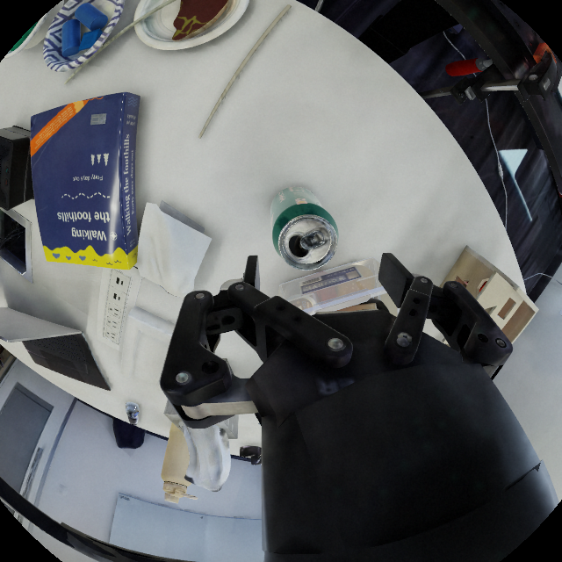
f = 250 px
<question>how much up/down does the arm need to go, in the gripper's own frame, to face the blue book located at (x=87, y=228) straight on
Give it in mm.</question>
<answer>You need 2 mm up.</answer>
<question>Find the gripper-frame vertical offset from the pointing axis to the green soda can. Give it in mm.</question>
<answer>Go 5 mm up.</answer>
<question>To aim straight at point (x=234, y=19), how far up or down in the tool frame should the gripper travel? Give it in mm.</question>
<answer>Around 253 mm up, I think.</answer>
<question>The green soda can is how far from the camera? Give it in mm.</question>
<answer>212 mm or so.</answer>
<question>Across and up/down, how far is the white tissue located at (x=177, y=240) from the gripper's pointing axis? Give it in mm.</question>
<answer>It's 154 mm to the left and 30 mm down in the gripper's frame.</answer>
